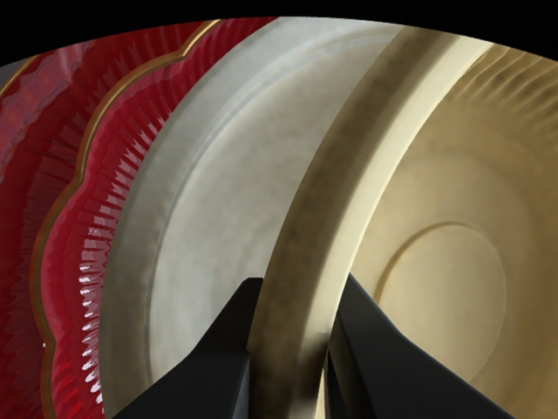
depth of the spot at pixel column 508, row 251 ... 0.187 m
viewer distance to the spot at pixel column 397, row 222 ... 0.167 m
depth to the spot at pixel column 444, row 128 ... 0.168 m
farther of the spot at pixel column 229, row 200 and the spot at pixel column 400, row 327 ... the spot at pixel column 229, row 200
